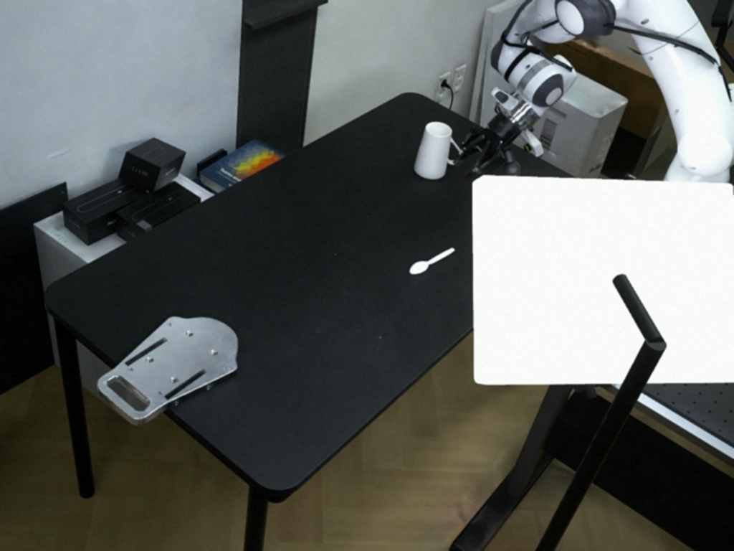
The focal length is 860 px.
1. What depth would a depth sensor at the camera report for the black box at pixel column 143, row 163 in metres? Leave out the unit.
2.24
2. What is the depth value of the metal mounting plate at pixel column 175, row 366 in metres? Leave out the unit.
1.66
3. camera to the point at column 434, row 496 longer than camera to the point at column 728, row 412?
Yes.
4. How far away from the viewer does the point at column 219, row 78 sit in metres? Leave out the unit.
2.51
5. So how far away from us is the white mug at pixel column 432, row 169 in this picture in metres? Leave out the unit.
2.24
